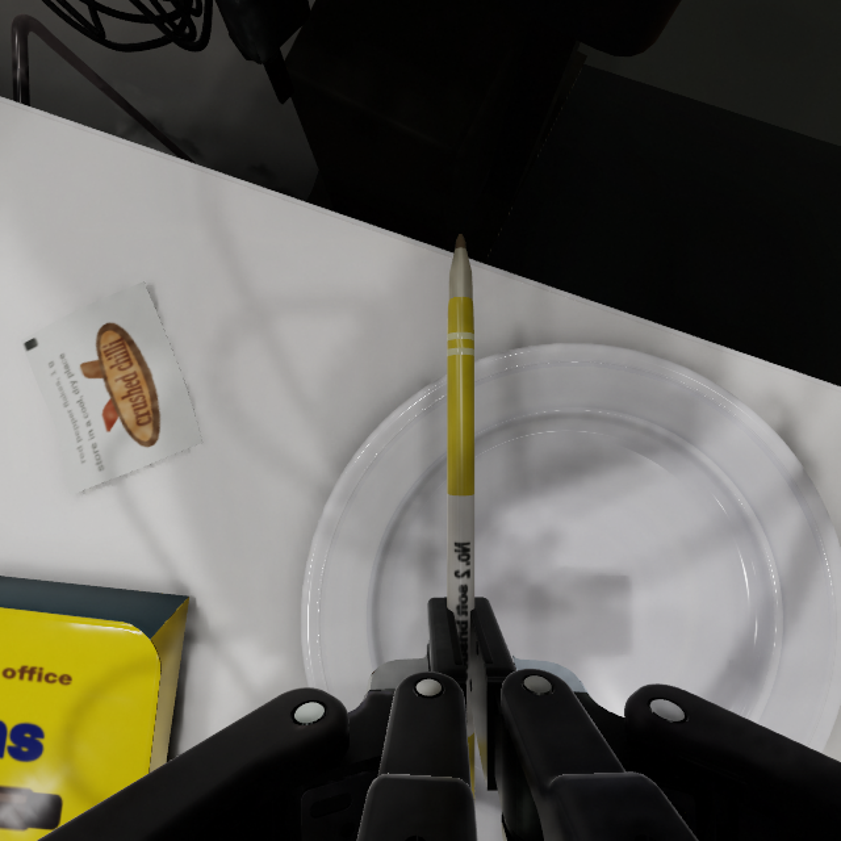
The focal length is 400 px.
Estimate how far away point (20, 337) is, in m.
0.15
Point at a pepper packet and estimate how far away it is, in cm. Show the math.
Position in the image: (136, 383)
Edges: (77, 310), (139, 468)
Apparent size = √((139 - 77)² + (468 - 310)²) = 170 px
Actual size ≈ 6.4 cm
Depth = focal length · actual size / apparent size = 400 · 6.4 / 170 = 15.1 cm
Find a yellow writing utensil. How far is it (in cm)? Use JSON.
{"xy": [456, 302], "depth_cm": 10.0}
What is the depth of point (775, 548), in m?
0.14
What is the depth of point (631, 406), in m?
0.14
